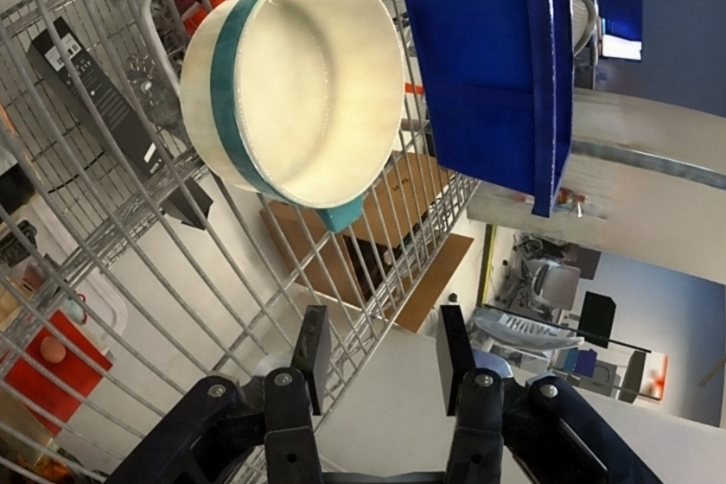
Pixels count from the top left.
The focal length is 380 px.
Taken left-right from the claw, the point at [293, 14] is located 2.2 inches to the left.
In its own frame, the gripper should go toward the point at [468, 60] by 2.9 inches to the right and 4.3 inches up.
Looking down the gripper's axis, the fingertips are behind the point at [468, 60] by 8.8 inches.
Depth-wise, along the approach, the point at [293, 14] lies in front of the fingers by 5.0 inches.
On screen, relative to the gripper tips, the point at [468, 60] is higher.
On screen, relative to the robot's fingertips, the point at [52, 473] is lower.
